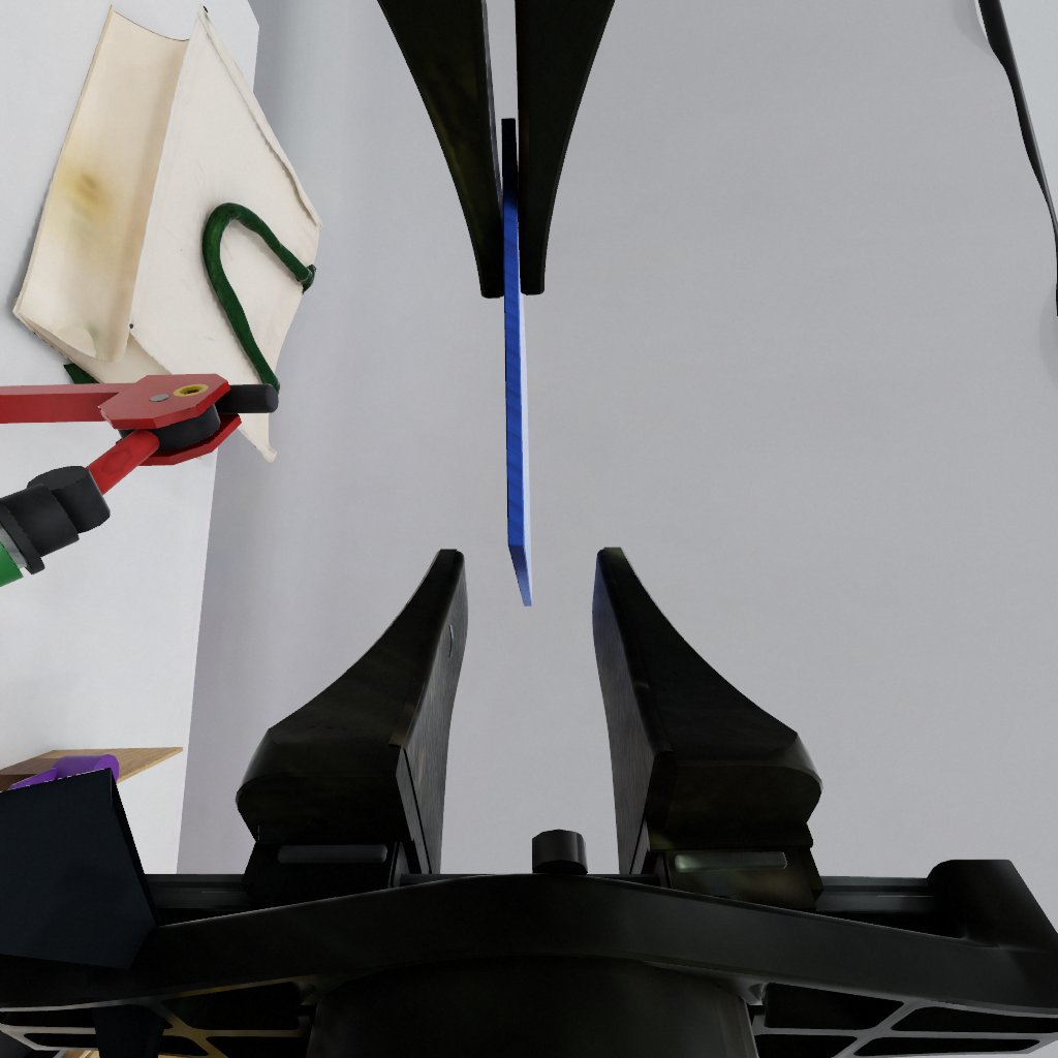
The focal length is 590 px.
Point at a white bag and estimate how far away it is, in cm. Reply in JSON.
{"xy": [141, 167], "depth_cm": 47.2}
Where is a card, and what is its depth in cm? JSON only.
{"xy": [517, 424], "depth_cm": 13.2}
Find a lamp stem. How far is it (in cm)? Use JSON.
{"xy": [196, 407], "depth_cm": 27.7}
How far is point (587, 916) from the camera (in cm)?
6.4
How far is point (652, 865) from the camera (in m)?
0.10
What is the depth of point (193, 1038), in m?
0.08
